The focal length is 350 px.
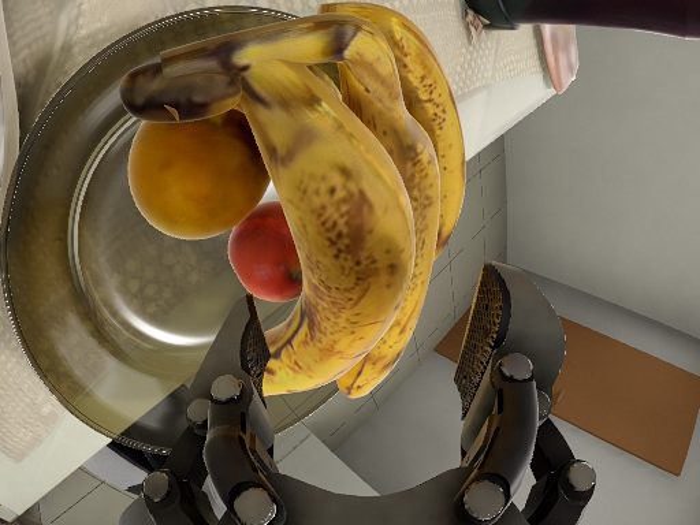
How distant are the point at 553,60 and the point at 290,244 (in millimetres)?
573

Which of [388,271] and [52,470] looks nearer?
[388,271]

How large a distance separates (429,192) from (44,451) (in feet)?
1.06

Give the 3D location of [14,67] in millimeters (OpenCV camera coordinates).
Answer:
(-177, -103, 103)

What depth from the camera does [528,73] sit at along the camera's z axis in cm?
46.3

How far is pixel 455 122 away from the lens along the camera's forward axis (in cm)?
17.8

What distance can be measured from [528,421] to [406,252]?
0.245 feet

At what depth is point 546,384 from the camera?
0.270ft

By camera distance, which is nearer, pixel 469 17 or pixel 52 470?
pixel 52 470

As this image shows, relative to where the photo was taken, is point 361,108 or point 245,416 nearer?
point 245,416

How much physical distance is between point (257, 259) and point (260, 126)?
10.3 centimetres

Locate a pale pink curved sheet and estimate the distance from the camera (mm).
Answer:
(562, 59), 465 mm

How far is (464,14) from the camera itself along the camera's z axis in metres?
0.32

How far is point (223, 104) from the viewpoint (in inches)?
3.47

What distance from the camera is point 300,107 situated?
3.62 inches

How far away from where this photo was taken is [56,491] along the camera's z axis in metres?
0.89

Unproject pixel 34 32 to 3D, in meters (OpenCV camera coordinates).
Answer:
(-0.168, -0.123, 0.103)

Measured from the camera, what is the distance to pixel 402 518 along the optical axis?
0.05 metres
